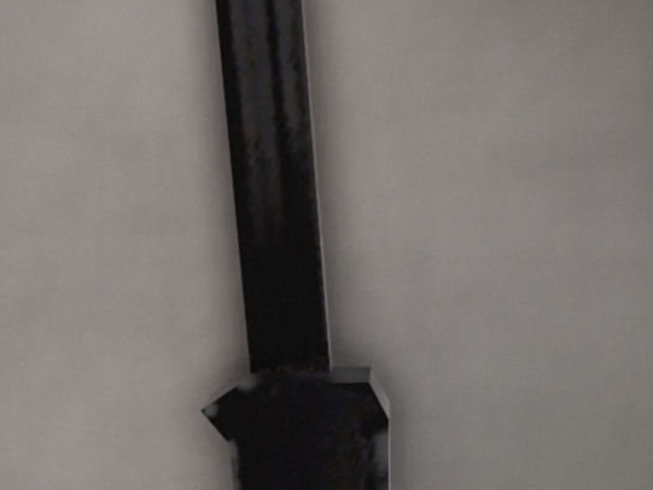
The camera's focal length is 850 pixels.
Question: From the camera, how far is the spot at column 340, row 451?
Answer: 156 millimetres

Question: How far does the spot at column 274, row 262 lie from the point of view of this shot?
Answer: 157 millimetres

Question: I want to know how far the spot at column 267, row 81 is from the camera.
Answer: 152 millimetres

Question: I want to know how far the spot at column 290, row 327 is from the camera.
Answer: 159 millimetres

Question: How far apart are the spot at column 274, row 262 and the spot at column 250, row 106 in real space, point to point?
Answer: 29 millimetres

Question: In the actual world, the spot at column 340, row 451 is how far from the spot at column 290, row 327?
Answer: 25 millimetres

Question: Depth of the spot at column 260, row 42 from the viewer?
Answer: 151 millimetres

